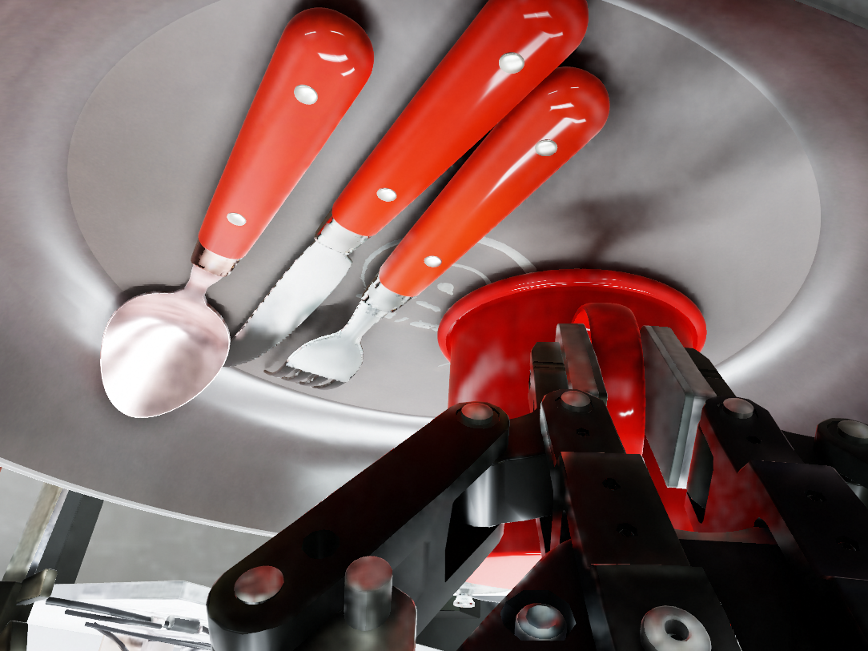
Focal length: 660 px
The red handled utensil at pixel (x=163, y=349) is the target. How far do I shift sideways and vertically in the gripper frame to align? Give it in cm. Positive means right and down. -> [-14.9, 3.1]
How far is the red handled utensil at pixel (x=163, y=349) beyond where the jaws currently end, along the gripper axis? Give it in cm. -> 6.8
